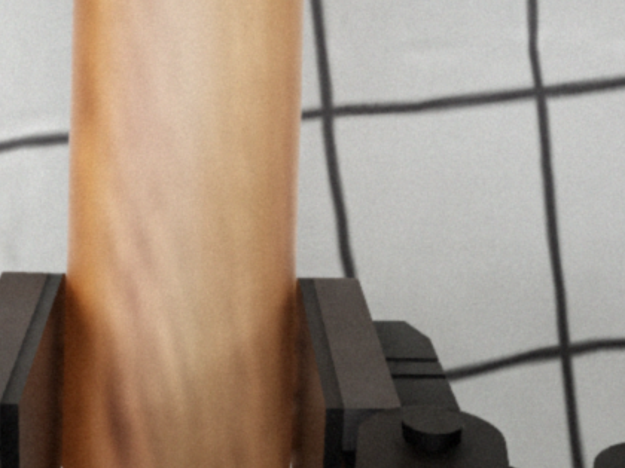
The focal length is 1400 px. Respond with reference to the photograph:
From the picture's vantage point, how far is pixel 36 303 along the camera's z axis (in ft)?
0.465

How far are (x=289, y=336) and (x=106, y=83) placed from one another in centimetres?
3.3

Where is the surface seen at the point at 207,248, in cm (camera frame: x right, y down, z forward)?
(-1.1, 0.1, 14.2)

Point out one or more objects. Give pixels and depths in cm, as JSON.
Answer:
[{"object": "wooden rolling pin", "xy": [192, 342], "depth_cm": 14.2}]

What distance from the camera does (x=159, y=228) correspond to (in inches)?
5.56

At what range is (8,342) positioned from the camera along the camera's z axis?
0.132m

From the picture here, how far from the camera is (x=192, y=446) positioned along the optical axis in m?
0.143

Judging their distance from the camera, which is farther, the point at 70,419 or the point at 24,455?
the point at 70,419

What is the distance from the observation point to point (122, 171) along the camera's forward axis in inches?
5.59

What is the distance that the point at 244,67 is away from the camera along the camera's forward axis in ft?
0.467

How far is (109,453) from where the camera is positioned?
144mm

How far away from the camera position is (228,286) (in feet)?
0.469

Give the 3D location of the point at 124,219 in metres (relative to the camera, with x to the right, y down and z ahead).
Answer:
(-0.019, -0.002, 0.142)

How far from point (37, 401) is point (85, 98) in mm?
33

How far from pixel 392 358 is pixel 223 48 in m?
0.036

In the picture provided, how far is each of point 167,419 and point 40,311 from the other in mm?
17
